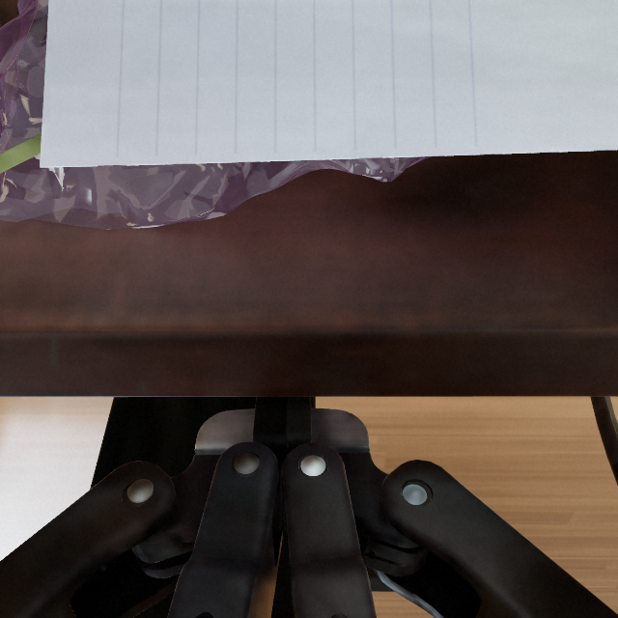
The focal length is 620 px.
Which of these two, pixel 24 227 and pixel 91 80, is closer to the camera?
pixel 91 80

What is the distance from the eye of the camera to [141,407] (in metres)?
0.319

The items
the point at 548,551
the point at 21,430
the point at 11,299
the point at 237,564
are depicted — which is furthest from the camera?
the point at 548,551

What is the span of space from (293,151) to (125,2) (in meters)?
0.043

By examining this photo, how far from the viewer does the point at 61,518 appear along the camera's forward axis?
0.106m

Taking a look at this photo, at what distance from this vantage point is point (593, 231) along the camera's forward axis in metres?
0.132

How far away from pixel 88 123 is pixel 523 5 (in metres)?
0.082

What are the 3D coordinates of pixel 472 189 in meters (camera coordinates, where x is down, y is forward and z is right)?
(-0.028, 0.144, 0.038)

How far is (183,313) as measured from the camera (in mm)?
115

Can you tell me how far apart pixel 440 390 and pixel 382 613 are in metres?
1.873

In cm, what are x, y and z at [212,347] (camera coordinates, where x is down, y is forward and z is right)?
(0.7, 11.5, -1.8)

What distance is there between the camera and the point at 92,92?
11.2 cm

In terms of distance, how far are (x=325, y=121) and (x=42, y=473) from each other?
136.1cm

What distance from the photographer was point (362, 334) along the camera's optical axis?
0.112 meters

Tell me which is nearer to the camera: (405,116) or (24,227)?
(405,116)

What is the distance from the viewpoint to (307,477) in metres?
0.112

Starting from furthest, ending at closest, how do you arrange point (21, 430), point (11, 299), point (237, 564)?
1. point (21, 430)
2. point (11, 299)
3. point (237, 564)

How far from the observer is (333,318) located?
0.114 m

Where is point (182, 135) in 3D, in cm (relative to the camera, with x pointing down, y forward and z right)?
(-3.1, 11.0, -2.3)

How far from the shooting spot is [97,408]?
44.88 inches

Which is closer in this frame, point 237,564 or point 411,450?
point 237,564

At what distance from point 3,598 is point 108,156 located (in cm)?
7.4

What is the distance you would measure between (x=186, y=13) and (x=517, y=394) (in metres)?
0.097
